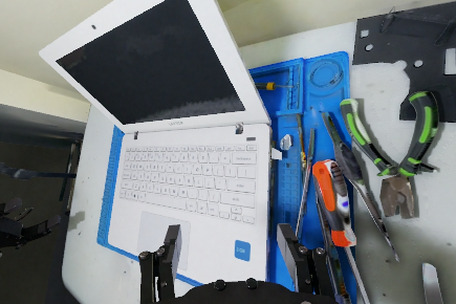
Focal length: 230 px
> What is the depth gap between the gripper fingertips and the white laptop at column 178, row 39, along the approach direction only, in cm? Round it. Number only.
10
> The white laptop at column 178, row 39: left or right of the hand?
left
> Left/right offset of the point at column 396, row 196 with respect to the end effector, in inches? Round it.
6 to the right
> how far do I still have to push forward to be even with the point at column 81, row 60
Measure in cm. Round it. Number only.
18
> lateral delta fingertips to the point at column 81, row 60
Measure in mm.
193 to the left
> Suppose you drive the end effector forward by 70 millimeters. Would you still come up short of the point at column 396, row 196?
No.
